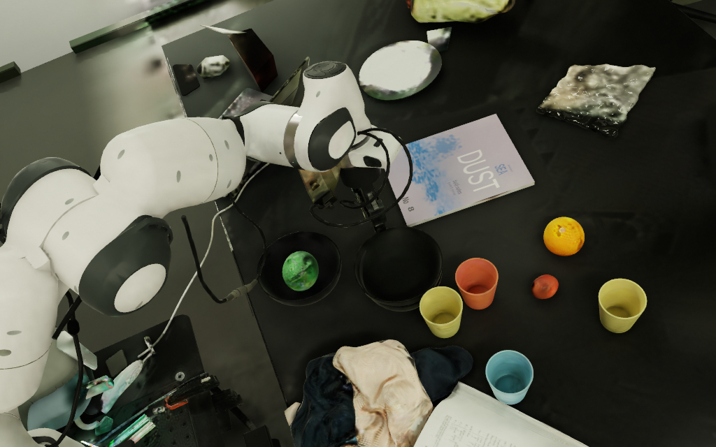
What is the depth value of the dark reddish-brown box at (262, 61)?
5.5ft.
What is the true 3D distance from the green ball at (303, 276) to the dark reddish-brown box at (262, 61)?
2.1ft.
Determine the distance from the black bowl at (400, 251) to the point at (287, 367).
1.0ft.
